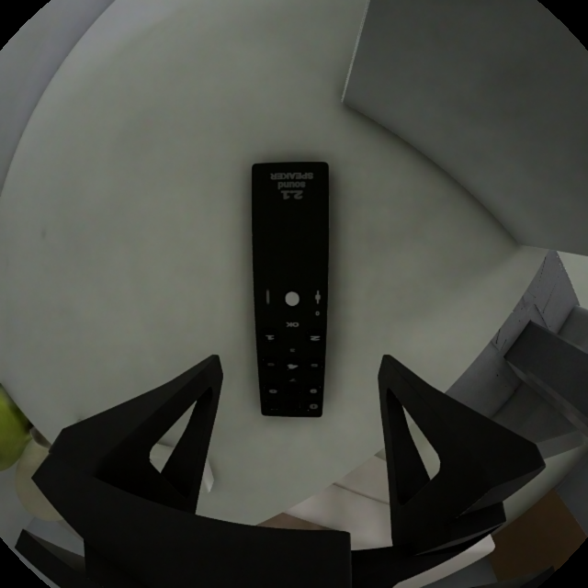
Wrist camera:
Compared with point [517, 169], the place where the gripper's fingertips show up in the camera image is lower.
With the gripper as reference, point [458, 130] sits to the right.
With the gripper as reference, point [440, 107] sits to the right.
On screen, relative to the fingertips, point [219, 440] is lower.
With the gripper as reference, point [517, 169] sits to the right.
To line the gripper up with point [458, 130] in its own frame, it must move 11 centimetres up.
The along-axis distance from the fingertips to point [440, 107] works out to 3 centimetres.
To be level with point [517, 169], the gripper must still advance 2 centimetres.
